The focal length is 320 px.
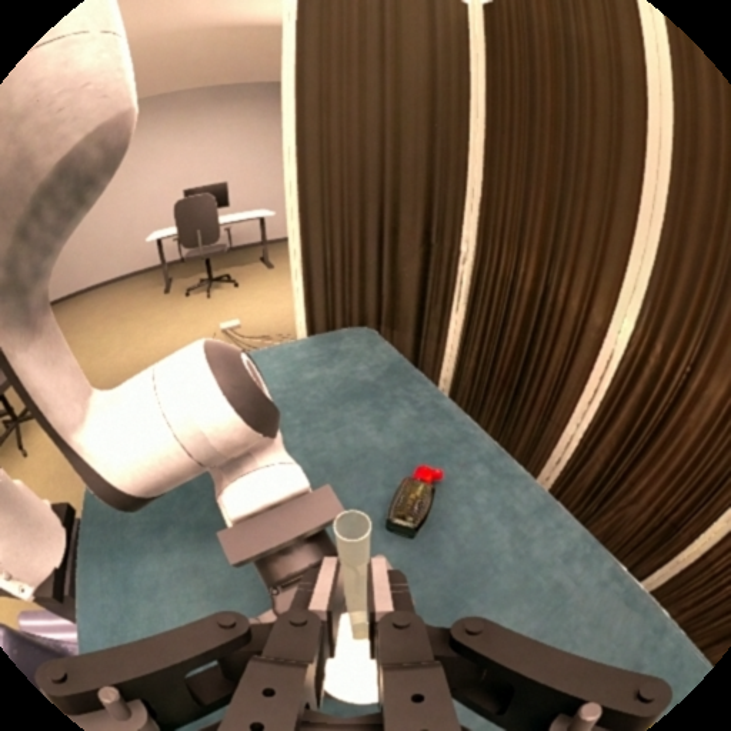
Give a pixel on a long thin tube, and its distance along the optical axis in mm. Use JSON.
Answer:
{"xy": [349, 536], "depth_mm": 102}

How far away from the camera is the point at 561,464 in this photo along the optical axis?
0.750 meters

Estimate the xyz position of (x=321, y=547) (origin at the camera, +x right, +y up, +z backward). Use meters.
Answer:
(-0.036, -0.149, -0.229)

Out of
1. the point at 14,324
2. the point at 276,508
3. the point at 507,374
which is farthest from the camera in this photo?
the point at 507,374

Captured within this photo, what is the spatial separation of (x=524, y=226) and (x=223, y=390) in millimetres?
782

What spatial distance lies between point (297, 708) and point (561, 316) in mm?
818

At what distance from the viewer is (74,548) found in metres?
0.278

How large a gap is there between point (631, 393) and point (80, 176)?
871mm

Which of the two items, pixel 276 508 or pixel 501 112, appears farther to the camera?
pixel 501 112

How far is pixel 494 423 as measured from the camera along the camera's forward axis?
976mm

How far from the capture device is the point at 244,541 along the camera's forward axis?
18.0cm

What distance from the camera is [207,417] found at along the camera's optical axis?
0.192 m

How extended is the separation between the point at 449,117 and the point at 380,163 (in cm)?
25.1

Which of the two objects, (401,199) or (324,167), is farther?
(401,199)

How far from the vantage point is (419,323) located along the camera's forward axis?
959 mm

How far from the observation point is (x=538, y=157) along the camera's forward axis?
562mm

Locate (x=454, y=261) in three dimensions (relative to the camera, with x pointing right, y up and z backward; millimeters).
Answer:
(268, 310, -893)

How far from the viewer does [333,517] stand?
205 mm

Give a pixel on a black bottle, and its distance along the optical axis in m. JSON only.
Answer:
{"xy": [419, 494], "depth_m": 0.380}
